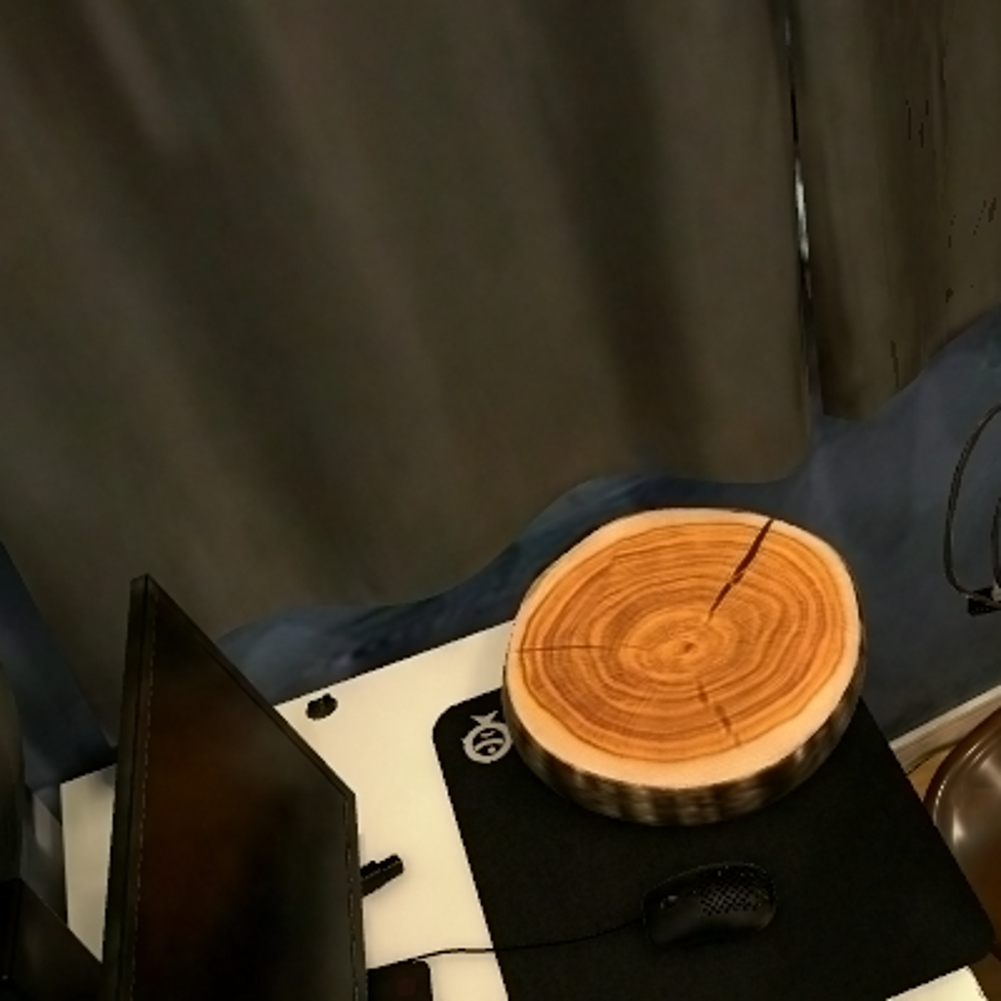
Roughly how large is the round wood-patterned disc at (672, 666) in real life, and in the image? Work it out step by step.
Actual span ~ 34.8 cm
Edges: (503, 666), (865, 666)
Span in the image = 865 - 503 = 362 px
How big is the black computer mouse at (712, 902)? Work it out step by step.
Actual span ~ 11.8 cm
Edges: (643, 916), (775, 890)
Span in the image = sqrt((775 - 643)**2 + (916 - 890)**2) = 135 px
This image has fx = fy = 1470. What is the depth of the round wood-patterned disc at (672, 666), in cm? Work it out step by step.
Depth = focal length * actual span / span in the image = 1470 * 34.8 / 362 = 141.3 cm
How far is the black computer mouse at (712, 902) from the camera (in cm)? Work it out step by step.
Depth = focal length * actual span / span in the image = 1470 * 11.8 / 135 = 128.5 cm
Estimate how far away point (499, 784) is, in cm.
141.2
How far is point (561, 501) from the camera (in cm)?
157.6
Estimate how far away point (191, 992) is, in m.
0.93
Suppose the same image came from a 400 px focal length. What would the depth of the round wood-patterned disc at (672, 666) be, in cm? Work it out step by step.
Depth = focal length * actual span / span in the image = 400 * 34.8 / 362 = 38.5 cm
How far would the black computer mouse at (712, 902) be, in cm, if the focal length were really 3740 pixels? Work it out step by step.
Depth = focal length * actual span / span in the image = 3740 * 11.8 / 135 = 326.9 cm
